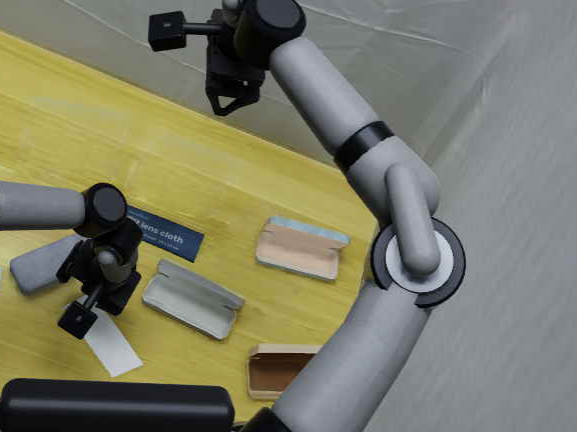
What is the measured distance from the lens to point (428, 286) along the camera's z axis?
669 millimetres

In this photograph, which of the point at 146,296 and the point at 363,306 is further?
the point at 146,296

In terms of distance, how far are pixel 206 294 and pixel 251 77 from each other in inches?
19.96

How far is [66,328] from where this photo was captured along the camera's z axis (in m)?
1.053

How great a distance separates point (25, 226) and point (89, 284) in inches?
8.18

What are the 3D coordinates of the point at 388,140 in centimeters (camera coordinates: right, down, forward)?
(9.5, -7.2, 71.1)

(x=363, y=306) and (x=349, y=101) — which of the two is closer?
(x=363, y=306)

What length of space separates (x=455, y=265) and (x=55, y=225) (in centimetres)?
51.8

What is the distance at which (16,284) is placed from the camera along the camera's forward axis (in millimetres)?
1218

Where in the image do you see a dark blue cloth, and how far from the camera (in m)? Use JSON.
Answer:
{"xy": [152, 223], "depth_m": 1.346}

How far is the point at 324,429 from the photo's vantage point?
2.069 ft

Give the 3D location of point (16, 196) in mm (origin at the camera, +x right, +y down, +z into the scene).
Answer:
(-325, -23, 894)

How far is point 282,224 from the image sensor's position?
1337mm

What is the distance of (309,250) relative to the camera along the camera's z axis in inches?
56.02

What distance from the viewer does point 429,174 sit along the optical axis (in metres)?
0.706

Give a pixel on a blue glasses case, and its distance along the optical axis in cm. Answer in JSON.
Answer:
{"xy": [287, 248], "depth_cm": 141.1}

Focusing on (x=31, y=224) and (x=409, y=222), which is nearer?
(x=409, y=222)

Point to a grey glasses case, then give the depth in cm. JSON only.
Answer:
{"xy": [181, 299], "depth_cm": 129.9}

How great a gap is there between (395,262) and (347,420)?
0.477 ft

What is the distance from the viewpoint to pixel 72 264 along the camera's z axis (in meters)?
1.096
